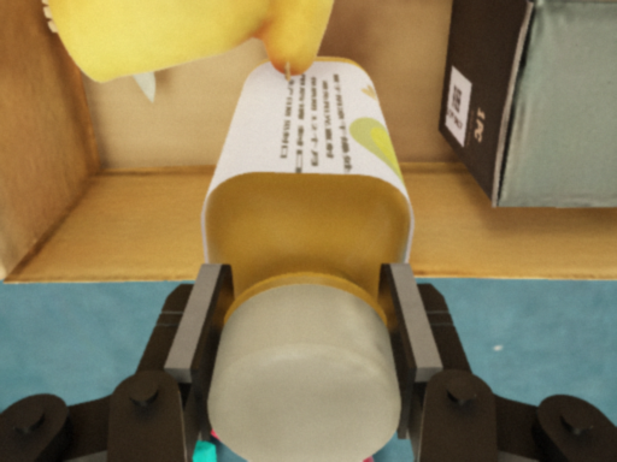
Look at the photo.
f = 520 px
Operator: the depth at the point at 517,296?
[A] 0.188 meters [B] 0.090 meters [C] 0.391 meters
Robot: [C] 0.391 meters
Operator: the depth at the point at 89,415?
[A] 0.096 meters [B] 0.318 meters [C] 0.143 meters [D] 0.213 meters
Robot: [A] 0.096 meters
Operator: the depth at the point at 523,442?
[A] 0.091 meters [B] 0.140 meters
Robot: [A] 0.091 meters
